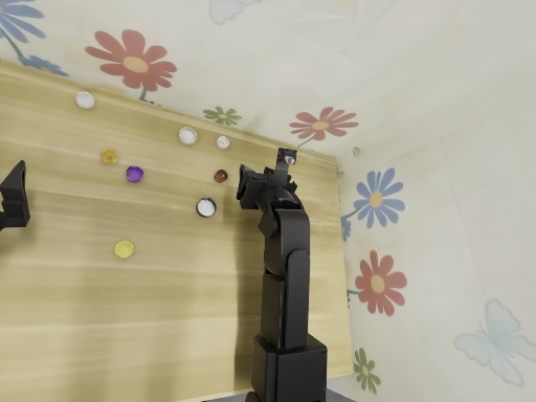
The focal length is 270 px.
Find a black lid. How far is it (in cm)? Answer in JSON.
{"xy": [206, 207], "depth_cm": 60.9}
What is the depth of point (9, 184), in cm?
32.6
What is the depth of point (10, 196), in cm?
33.2
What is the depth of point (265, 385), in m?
0.40
